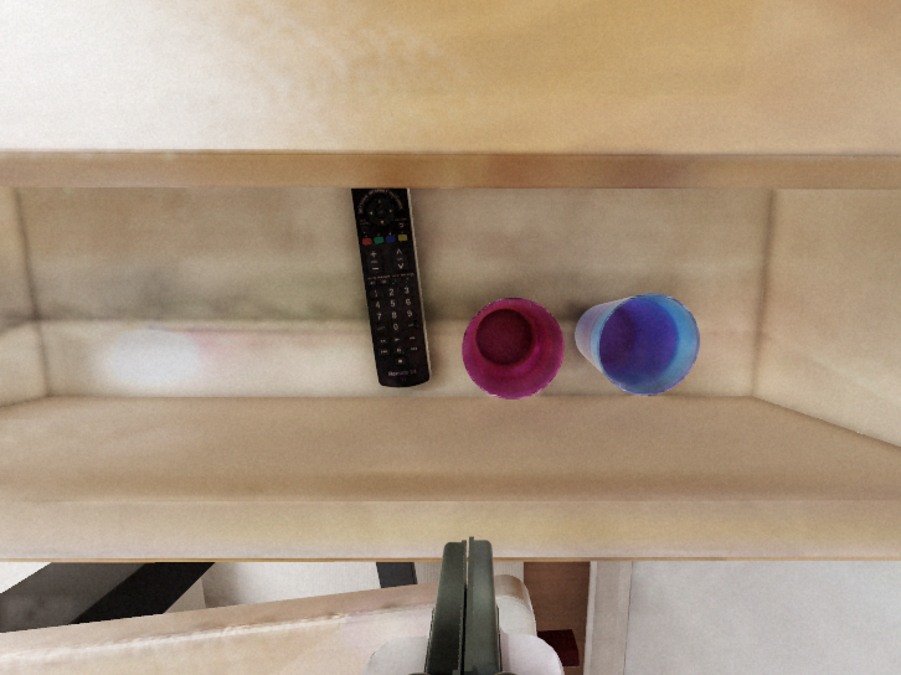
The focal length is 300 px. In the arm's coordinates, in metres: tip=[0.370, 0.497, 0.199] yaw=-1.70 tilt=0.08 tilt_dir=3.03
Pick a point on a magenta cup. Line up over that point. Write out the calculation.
Magenta cup: at (495, 338)
Where the gripper would land: (473, 387)
Error right in the image ≈ 0.023 m
Error up in the image ≈ 0.051 m
Image right, in the arm's axes = (cos(yaw), sin(yaw)) = (cos(-1.70), sin(-1.70)) = (-0.129, -0.992)
Image up, in the arm's axes = (-sin(yaw), cos(yaw)) = (0.992, -0.129)
Move = error right × image right + error up × image up = 0.023 × (-0.129, -0.992) + 0.051 × (0.992, -0.129) = (0.048, -0.029) m
New position = tip + move = (0.370, 0.497) + (0.048, -0.029) = (0.418, 0.468) m
Distance to move = √(0.048² + (-0.029)²) = 0.056 m
Lined up before moving (within 0.02 m)? 0.056 ≥ 0.02, so no
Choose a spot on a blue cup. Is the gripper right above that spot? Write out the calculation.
Blue cup: at (627, 333)
Where the gripper would land: (473, 387)
Error right in the image ≈ 0.154 m
Error up in the image ≈ 0.056 m
Image right, in the arm's axes = (cos(yaw), sin(yaw)) = (cos(-1.70), sin(-1.70)) = (-0.129, -0.992)
Image up, in the arm's axes = (-sin(yaw), cos(yaw)) = (0.992, -0.129)
Move = error right × image right + error up × image up = 0.154 × (-0.129, -0.992) + 0.056 × (0.992, -0.129) = (0.036, -0.160) m
New position = tip + move = (0.370, 0.497) + (0.036, -0.160) = (0.406, 0.337) m
Distance to move = √(0.036² + (-0.160)²) = 0.164 m
Lined up (within 0.02 m)? 0.164 ≥ 0.02, so no
